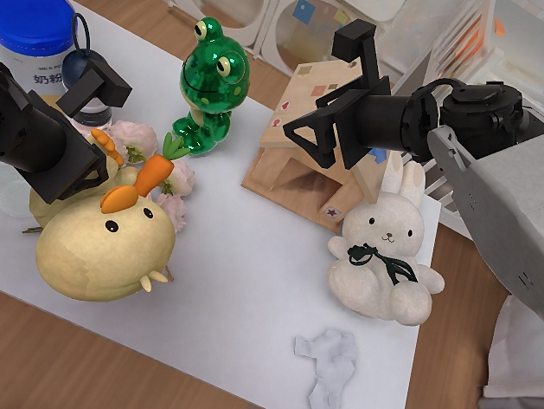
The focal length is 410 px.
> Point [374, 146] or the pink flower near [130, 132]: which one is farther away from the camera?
the pink flower near [130, 132]
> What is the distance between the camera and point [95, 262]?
423 mm
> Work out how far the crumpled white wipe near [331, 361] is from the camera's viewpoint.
747 mm
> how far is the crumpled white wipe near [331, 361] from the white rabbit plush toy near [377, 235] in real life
248 mm
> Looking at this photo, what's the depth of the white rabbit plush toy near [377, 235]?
763 mm
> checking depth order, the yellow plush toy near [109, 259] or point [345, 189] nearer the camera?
the yellow plush toy near [109, 259]
